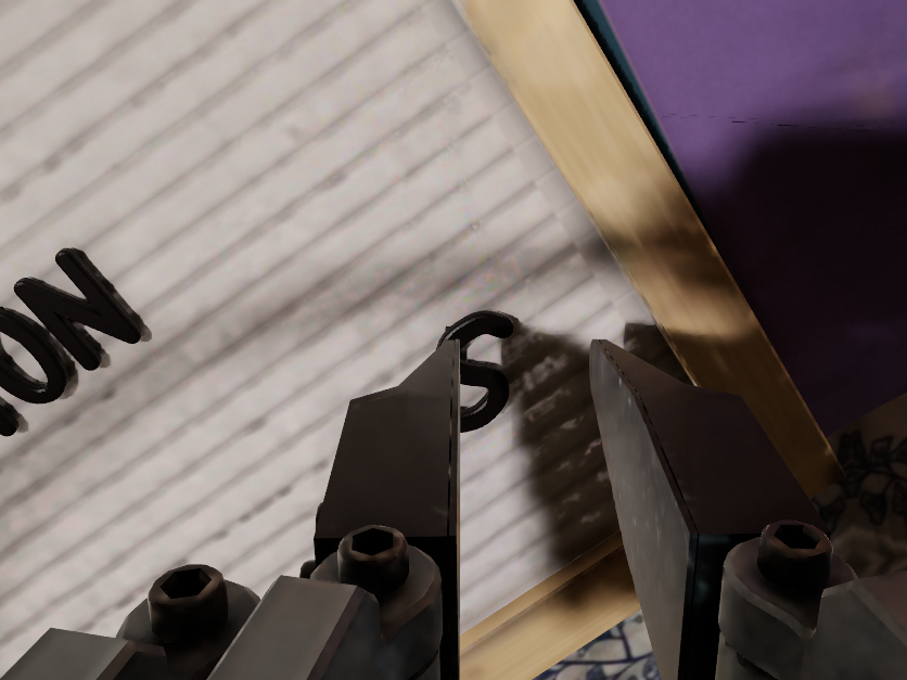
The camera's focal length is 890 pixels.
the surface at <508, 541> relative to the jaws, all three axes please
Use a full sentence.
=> The end effector reaches the surface at <508, 541> with its fingertips after moving 1 millimetre left, 48 millimetres down and 22 millimetres forward.
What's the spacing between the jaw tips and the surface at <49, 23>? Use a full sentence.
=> The surface at <49, 23> is located 85 millimetres from the end effector's fingertips.
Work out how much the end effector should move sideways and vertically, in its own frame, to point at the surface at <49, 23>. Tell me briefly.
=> The gripper should go 69 millimetres left and 48 millimetres up.
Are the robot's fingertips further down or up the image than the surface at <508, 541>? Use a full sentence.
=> The robot's fingertips are further up in the image.
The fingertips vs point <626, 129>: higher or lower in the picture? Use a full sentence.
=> In the picture, the fingertips appear lower than point <626, 129>.
